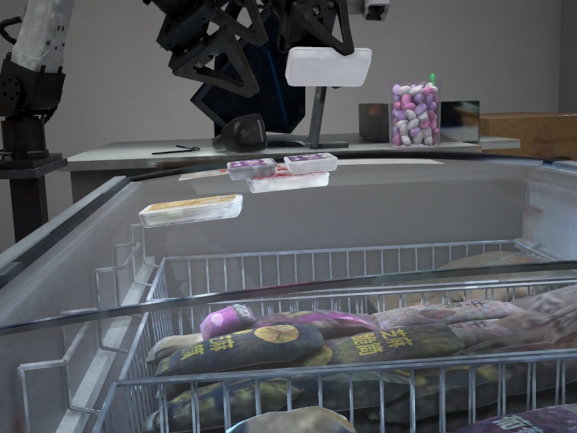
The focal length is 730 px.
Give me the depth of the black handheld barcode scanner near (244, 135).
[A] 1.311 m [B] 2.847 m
[A]

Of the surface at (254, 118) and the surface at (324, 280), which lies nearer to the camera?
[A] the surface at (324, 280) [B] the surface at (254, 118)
[A]

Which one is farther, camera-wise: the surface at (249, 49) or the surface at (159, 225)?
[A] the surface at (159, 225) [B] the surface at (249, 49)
[B]

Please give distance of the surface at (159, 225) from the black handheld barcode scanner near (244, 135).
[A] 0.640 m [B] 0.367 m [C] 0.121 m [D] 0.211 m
[A]

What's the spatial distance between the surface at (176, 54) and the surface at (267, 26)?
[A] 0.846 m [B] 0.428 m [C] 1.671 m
[A]

